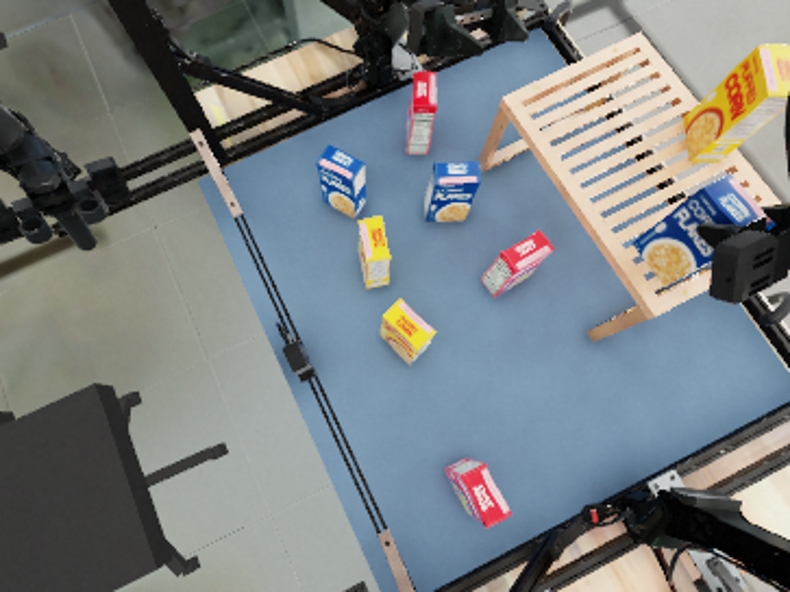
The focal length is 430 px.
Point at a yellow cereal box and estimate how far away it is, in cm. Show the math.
Position in the image: (706, 133)
Edge pixels: (722, 82), (761, 128)
Size in the image = √((761 - 722)² + (128 - 82)²) = 60 px
Physical size ≈ 8.0 cm
Depth = focal length × physical size / size in the image = 430 × 8.0 / 60 = 57.3 cm
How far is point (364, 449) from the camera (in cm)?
71.8
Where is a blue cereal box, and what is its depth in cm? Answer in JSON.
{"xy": [693, 253], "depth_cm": 50.2}
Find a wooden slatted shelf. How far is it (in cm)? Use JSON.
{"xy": [516, 107], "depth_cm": 65.7}
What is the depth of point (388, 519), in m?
0.693
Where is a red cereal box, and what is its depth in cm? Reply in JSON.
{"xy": [473, 490], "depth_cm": 58.0}
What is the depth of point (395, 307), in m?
0.636
